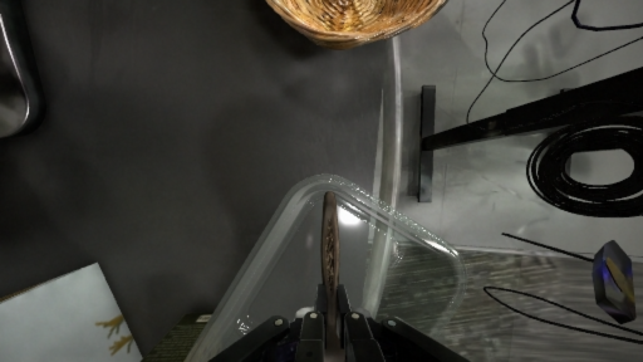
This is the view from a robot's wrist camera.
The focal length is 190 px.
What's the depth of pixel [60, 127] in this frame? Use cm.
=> 17.0 centimeters
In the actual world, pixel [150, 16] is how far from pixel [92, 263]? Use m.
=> 0.226 meters
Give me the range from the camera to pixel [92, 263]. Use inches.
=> 7.0 inches
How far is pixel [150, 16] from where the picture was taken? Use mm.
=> 166 millimeters
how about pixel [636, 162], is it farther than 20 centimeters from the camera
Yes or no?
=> yes
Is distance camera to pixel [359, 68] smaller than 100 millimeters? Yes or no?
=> no
